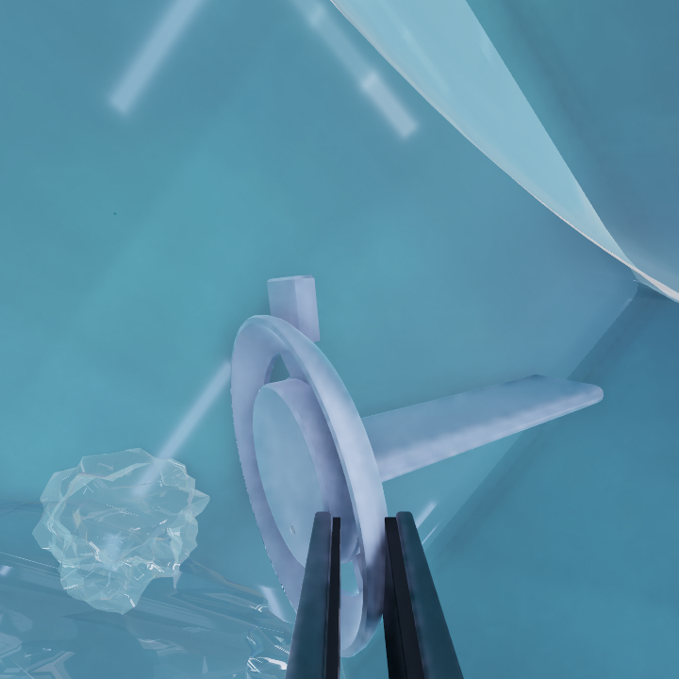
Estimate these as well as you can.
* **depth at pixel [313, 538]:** 3.5 inches
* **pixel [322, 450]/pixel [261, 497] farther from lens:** pixel [261, 497]
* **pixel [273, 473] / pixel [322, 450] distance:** 1.7 inches
